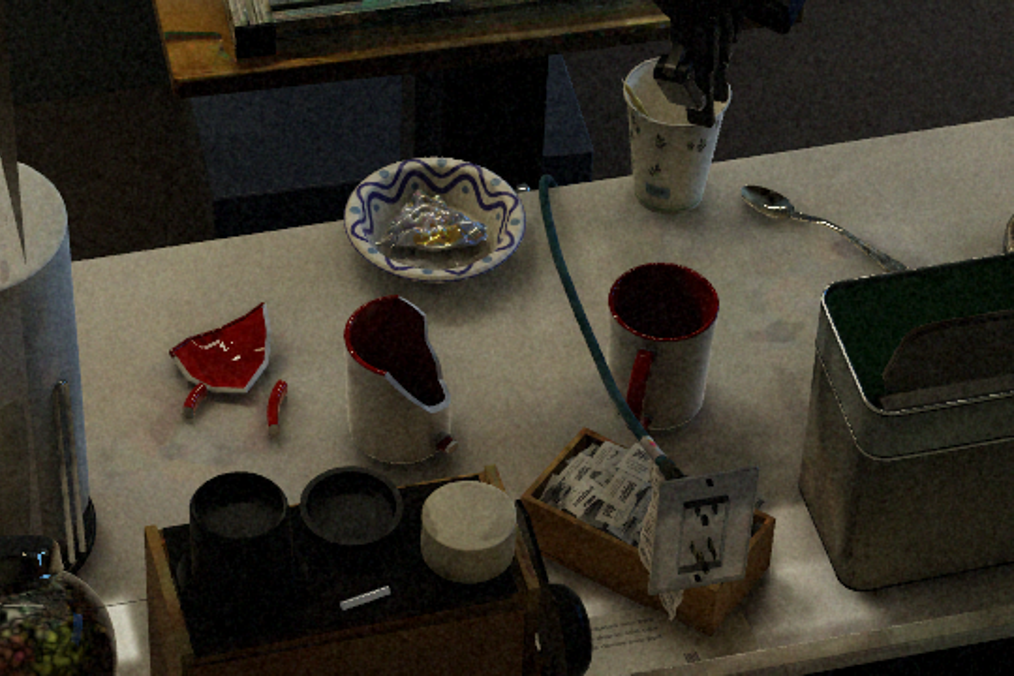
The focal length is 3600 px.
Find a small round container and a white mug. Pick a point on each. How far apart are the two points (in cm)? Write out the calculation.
Small round container: pixel (451, 539), depth ~ 247.1 cm
White mug: pixel (641, 346), depth ~ 279.4 cm
Difference across the image ~ 20.0 cm
Depth difference = 279.4 - 247.1 = 32.3 cm
Straight-line distance = sqrt(difference across the image**2 + depth difference**2) = sqrt(20.0**2 + 32.3**2) = 38.0 cm
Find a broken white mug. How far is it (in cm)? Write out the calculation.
Location: (404, 429)
Edges: (381, 297), (407, 463)
Span in the image = sqrt((407 - 381)**2 + (463 - 297)**2) = 168 px
Physical span ~ 13.3 cm
Depth = focal length * physical span / span in the image = 3600 * 13.3 / 168 = 285.0 cm
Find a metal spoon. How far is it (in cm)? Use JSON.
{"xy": [772, 207], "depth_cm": 304.9}
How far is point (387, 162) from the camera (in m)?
4.08
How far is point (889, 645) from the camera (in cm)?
259.2
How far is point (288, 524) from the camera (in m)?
2.44
